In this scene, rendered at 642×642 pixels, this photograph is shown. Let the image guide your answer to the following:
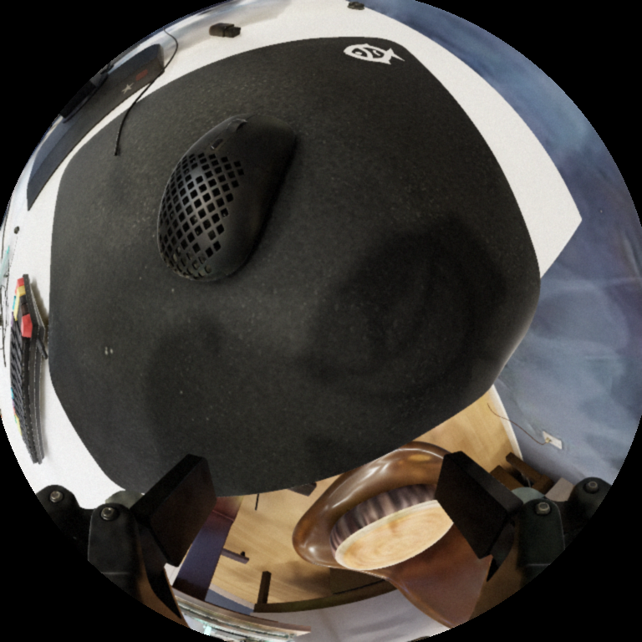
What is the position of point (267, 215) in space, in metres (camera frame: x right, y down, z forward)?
(-0.031, -0.062, 0.123)

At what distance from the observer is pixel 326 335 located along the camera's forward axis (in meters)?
0.127

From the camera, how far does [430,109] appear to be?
4.71 inches

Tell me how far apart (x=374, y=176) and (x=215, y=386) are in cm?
16.3

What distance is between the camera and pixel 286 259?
12.4cm

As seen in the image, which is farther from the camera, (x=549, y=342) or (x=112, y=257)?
(x=549, y=342)

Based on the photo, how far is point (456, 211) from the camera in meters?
0.125

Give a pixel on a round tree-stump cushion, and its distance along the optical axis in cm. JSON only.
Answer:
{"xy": [405, 532], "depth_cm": 34.8}

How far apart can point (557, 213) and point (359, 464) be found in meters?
0.306

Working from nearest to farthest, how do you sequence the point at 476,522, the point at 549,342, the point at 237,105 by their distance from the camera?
1. the point at 476,522
2. the point at 237,105
3. the point at 549,342

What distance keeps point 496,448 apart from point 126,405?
5.218 feet

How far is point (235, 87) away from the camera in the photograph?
0.115 m

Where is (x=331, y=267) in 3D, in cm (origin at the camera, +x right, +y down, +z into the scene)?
(0.6, -2.9, 12.5)

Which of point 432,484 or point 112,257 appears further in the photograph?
point 432,484

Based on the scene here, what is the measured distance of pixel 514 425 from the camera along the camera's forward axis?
84.3cm

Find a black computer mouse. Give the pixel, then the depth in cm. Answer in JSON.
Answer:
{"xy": [196, 212], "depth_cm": 9.0}

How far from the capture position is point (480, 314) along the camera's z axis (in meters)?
0.127

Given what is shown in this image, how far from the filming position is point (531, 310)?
138 millimetres

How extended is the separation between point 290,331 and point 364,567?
71.4 centimetres
